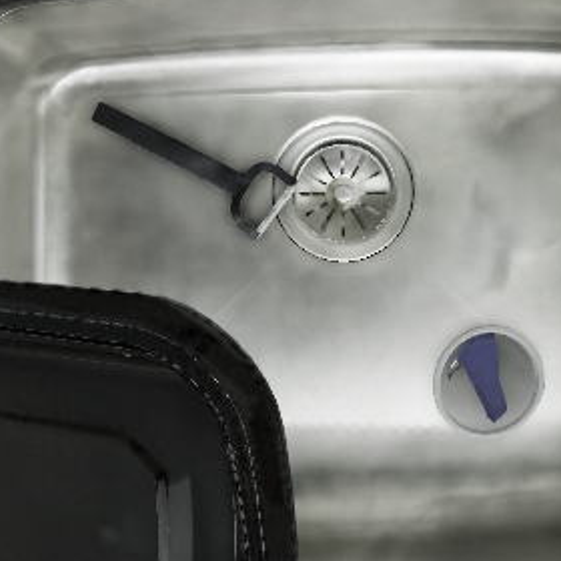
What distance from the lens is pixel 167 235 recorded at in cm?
52.8

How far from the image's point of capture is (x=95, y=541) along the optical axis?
0.17 metres

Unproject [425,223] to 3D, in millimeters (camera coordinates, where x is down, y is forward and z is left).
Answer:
(-45, 509, -119)

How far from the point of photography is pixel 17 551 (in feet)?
0.59

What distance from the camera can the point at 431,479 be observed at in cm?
51.6

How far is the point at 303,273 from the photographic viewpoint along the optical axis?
521 mm

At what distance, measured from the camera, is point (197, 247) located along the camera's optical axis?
1.729 ft

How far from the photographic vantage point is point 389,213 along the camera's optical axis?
1.693ft

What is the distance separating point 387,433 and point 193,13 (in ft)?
1.20

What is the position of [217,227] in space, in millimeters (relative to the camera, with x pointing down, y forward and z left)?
(-44, 525, 52)

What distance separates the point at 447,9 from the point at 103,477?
385 millimetres

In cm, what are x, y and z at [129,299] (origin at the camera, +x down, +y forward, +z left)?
(0.4, 12.0, 2.9)

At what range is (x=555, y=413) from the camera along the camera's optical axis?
0.50 m

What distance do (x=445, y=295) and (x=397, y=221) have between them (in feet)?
0.24

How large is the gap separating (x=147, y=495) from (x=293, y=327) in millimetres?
357

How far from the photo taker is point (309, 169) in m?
0.52
